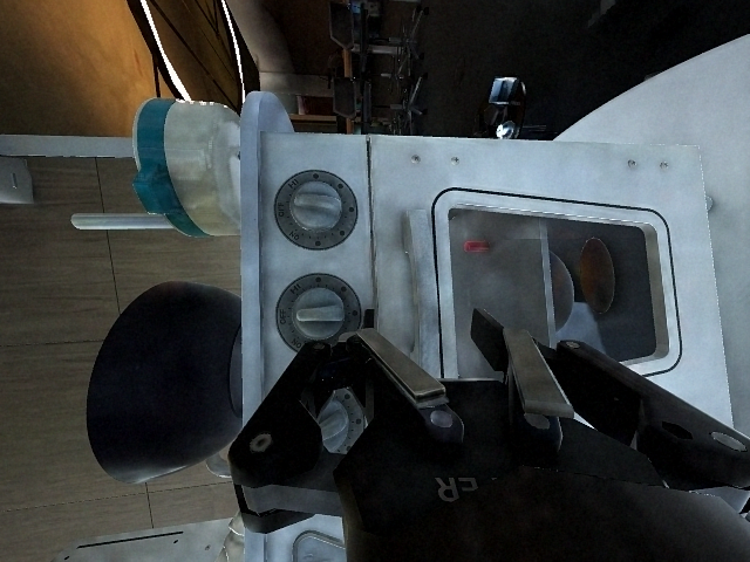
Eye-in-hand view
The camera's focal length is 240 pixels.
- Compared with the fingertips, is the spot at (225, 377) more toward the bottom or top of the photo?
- Bottom
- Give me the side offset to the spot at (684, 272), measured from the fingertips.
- 9.0 in right
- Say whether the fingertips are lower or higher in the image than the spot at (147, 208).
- Lower
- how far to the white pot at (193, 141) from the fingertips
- About 8.7 in
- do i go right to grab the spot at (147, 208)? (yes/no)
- No
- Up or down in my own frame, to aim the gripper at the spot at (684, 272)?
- Up
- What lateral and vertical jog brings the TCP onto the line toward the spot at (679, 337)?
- 8.6 in right and 1.2 in down
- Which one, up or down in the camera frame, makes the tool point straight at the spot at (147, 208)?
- Up
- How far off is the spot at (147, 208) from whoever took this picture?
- About 7.3 in
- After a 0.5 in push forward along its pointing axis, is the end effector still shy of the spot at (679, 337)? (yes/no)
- Yes
